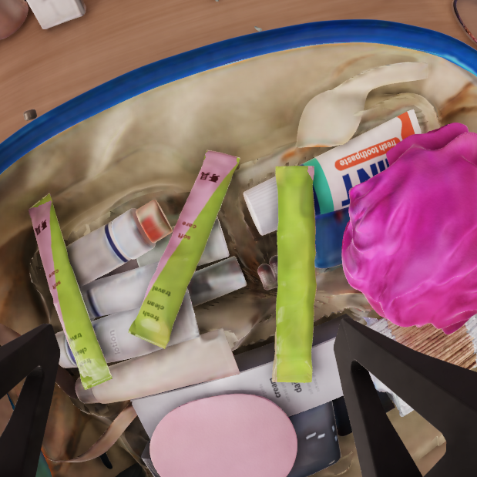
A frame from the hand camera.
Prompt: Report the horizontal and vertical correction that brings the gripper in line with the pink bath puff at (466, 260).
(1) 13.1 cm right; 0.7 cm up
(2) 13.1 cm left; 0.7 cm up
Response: 1

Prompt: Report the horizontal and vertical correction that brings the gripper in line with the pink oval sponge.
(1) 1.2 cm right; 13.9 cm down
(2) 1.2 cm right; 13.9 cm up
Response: 1

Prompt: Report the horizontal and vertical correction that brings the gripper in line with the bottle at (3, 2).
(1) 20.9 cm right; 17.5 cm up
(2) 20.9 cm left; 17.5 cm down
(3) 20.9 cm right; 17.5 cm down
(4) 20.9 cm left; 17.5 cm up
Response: 4

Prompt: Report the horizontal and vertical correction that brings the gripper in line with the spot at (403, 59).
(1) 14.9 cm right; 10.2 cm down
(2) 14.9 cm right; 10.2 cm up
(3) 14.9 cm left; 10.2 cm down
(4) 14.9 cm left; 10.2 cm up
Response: 2

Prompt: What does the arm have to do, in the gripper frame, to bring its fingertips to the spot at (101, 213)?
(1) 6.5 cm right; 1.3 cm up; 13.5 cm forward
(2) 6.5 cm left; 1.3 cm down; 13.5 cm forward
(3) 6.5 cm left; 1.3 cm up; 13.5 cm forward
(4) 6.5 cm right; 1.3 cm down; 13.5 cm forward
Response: 2

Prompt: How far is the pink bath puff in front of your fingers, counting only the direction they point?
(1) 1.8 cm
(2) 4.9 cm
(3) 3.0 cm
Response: 3

